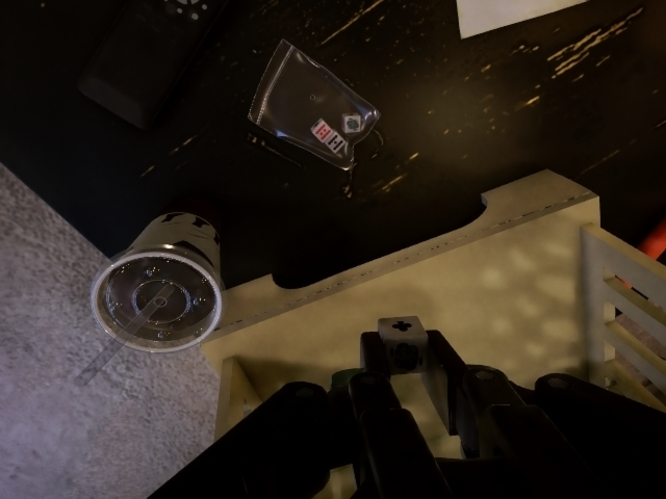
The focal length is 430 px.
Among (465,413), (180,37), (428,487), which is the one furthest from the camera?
(180,37)

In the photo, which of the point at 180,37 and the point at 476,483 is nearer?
the point at 476,483

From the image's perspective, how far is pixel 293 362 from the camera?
0.45m

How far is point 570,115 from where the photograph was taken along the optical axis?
465mm

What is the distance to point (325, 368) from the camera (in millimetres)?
461

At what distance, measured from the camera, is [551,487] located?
2.92 inches

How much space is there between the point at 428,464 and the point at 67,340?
1059 millimetres

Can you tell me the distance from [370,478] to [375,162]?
15.46 inches

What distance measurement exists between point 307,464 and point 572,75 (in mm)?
483

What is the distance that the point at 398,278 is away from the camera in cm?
42.4

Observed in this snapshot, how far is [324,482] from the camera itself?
0.12 m

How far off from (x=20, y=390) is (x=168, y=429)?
0.35m

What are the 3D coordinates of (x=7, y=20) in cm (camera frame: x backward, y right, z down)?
(-35.1, -26.6, -18.8)

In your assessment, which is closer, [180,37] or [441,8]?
[180,37]

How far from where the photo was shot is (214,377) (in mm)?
1051

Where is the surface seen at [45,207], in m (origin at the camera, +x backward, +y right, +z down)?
(-0.803, -0.539, -0.079)

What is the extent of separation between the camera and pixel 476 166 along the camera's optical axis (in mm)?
475
